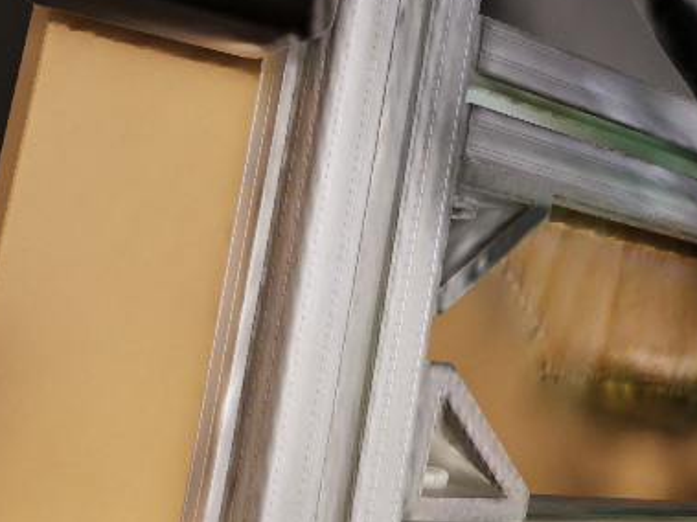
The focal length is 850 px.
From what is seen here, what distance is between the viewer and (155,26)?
7.63 inches

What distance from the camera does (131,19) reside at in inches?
7.49

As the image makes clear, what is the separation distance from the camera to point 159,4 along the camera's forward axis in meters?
0.176

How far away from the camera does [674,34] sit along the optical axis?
0.638ft

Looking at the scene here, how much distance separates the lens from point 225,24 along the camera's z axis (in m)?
0.185

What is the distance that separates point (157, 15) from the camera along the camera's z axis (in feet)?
0.606
